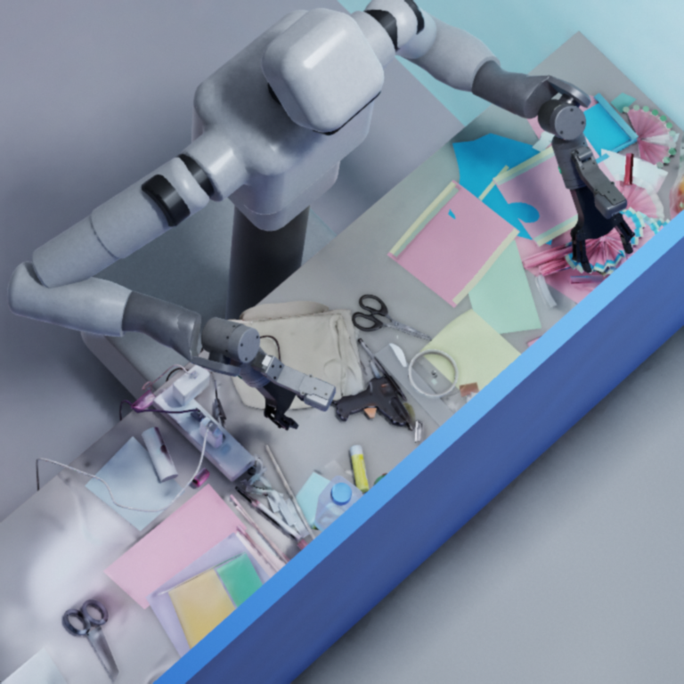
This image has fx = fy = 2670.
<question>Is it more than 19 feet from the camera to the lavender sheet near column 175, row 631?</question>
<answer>No</answer>
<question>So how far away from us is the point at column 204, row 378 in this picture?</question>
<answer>Approximately 14.9 feet.</answer>
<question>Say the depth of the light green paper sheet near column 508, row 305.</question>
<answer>Approximately 15.4 feet.</answer>
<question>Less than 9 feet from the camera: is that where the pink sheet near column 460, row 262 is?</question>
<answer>No</answer>
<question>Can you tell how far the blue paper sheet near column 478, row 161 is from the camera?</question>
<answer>It's 15.7 feet away.</answer>
